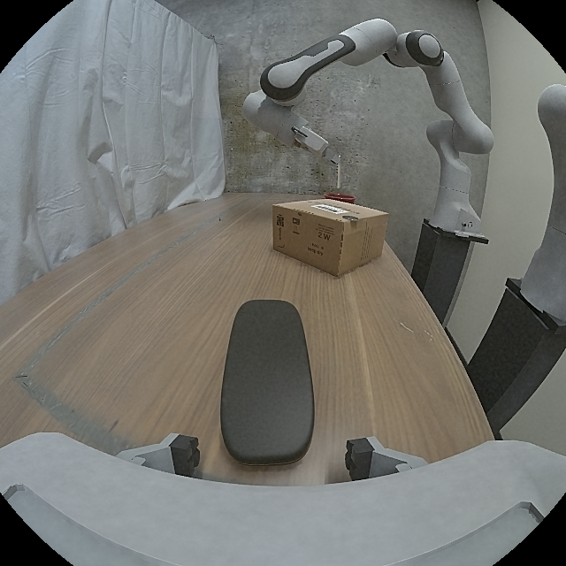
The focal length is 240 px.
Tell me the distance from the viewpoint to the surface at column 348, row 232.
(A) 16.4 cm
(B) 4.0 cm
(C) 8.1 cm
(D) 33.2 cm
(D) 33.2 cm
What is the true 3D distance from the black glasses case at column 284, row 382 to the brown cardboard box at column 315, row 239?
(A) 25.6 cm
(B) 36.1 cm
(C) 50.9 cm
(A) 25.6 cm
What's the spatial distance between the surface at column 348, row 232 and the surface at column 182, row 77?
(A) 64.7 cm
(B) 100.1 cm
(B) 100.1 cm
